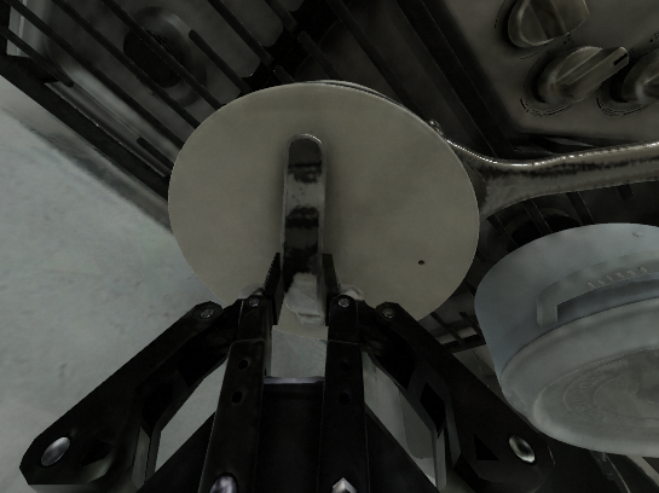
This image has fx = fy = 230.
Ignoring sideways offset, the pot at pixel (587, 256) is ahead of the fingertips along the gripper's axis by 0.054 metres.
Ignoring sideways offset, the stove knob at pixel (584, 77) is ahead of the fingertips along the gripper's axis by 0.092 metres.
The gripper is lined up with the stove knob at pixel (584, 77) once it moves 0.221 metres right and 0.112 metres up.
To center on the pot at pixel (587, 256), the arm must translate right.
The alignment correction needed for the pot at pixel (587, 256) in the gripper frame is 0.259 metres right and 0.034 metres down.
